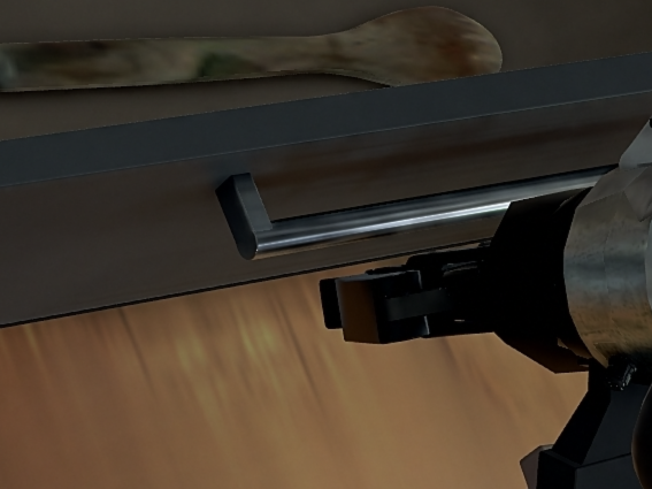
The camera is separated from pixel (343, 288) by 130 centimetres.
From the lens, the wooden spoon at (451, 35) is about 158 centimetres away.
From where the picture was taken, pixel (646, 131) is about 123 centimetres away.
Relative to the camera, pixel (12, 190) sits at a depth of 125 centimetres.
